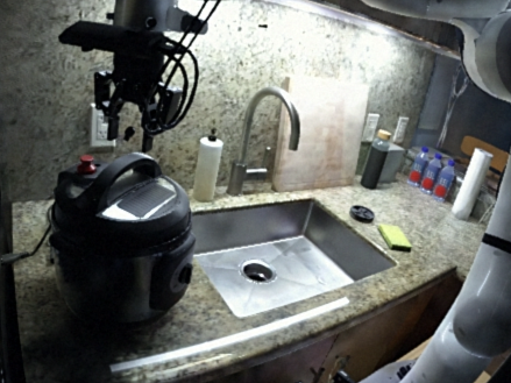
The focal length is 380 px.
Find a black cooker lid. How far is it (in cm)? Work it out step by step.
Position in the image: (134, 181)
Endpoints: (55, 200), (189, 200)
Size in pixels = 189 − 55 = 134 px
Physical size ≈ 21.5 cm
Depth = focal length × physical size / size in pixels = 380 × 21.5 / 134 = 61.0 cm
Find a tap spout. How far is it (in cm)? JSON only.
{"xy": [293, 111], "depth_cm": 90.4}
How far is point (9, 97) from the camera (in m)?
0.788
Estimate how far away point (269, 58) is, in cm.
106.8
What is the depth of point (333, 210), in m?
1.172
